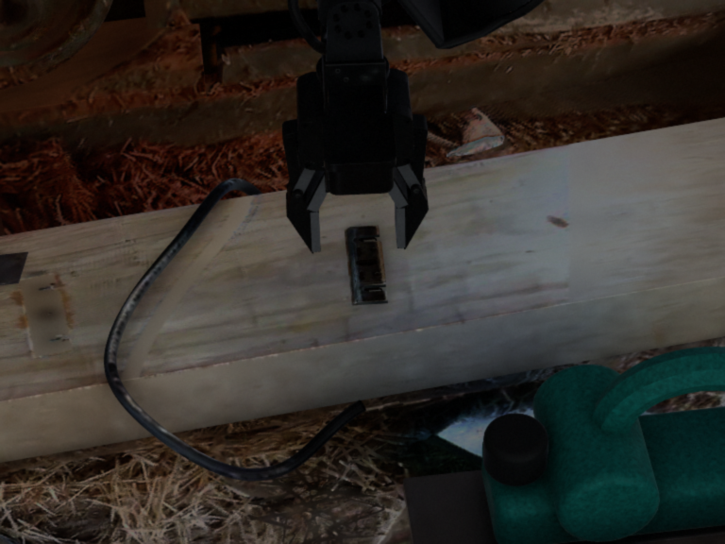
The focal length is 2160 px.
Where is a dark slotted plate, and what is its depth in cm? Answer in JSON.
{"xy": [371, 277], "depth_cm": 160.0}
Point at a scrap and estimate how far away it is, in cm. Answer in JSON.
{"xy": [496, 141], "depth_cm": 289.6}
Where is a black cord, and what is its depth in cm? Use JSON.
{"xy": [147, 280], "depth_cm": 158.0}
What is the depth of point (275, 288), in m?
1.599
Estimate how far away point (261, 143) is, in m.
2.773
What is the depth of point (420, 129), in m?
1.487
